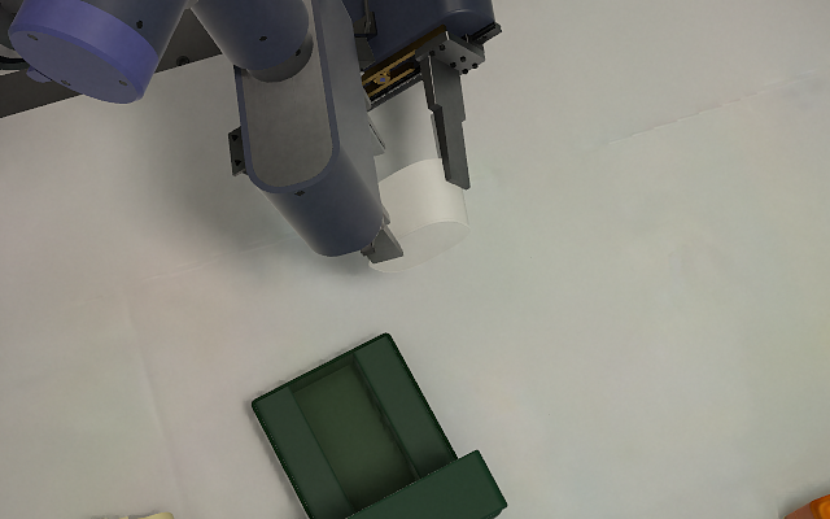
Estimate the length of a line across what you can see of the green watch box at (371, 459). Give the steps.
True size ≈ 10.3 cm
Edge pixels: (297, 498), (439, 425)
Size in the image = √((439 − 297)² + (498 − 425)²) = 160 px
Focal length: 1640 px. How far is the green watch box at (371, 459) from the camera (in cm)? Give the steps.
Distance = focal length × true size / size in the image = 1640 × 10.3 / 160 = 105.6 cm
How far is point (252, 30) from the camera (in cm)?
76.3
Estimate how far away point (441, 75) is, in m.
1.006
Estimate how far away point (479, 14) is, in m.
0.999
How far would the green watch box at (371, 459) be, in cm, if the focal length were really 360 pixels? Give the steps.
Distance = focal length × true size / size in the image = 360 × 10.3 / 160 = 23.2 cm
